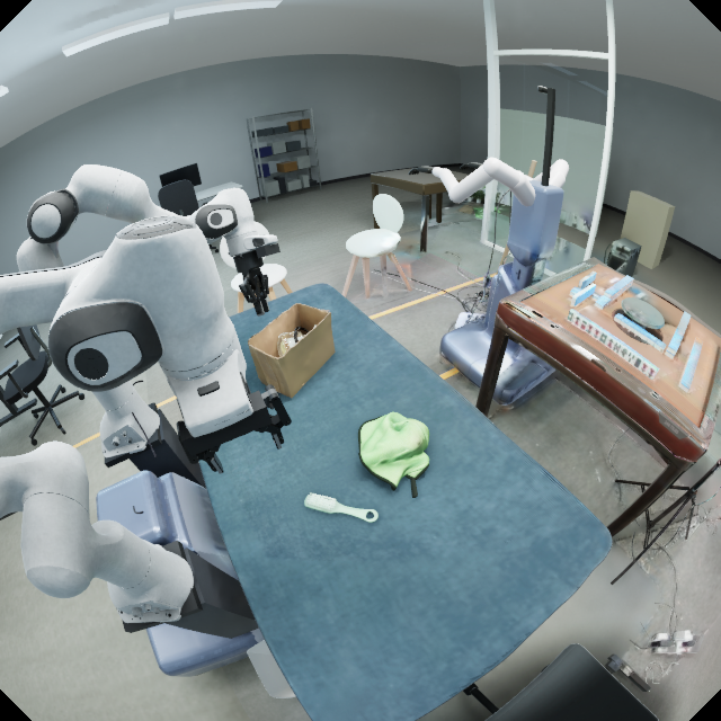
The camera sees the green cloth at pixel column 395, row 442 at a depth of 72.5 centimeters.
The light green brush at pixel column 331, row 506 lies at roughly 67.1 centimeters from the camera.
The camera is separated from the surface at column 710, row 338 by 99.5 centimeters.
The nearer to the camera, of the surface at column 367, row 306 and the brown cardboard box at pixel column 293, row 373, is the brown cardboard box at pixel column 293, row 373.
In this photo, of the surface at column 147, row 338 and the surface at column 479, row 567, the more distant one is the surface at column 479, row 567.
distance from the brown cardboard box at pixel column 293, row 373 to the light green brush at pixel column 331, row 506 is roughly 39.1 centimeters
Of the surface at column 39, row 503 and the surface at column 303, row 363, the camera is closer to the surface at column 39, row 503.
